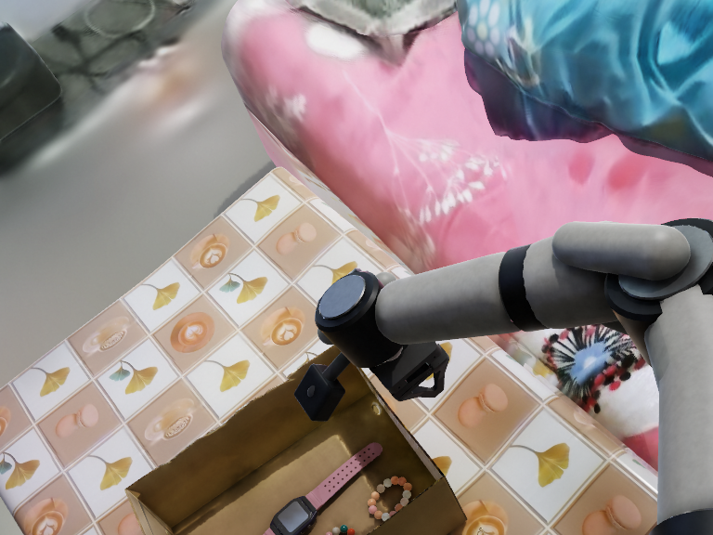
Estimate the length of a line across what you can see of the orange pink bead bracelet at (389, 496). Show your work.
True span ≈ 5.6 cm
Opposite edges: (369, 512), (407, 483)
Apparent span = sqrt((407 - 369)^2 + (512 - 483)^2) = 48 px
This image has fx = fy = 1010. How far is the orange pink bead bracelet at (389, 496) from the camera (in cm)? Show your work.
Distance from the camera = focal length * true span / apparent span = 1010 * 5.6 / 48 = 117.8 cm
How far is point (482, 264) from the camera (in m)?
0.755
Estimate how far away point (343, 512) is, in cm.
120.2
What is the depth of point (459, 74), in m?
1.515
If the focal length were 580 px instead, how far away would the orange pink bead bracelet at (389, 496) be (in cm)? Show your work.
Distance from the camera = focal length * true span / apparent span = 580 * 5.6 / 48 = 67.7 cm
